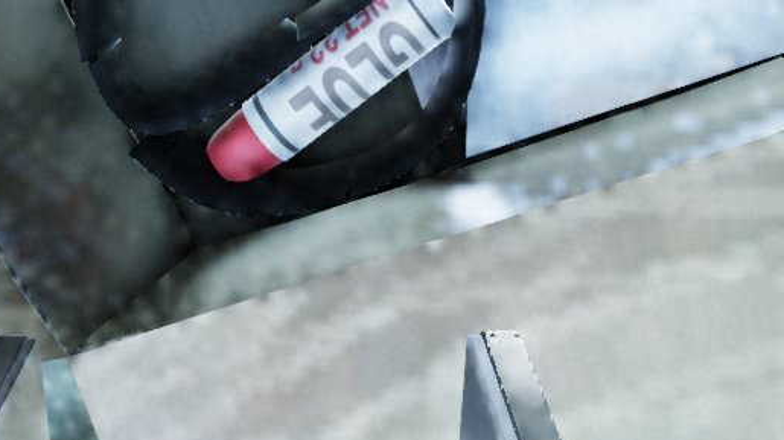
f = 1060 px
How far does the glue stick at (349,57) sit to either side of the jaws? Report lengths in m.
0.029 m right
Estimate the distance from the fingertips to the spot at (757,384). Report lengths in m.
0.253 m
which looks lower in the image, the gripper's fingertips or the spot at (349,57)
the gripper's fingertips
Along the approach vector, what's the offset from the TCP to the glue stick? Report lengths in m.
0.316 m
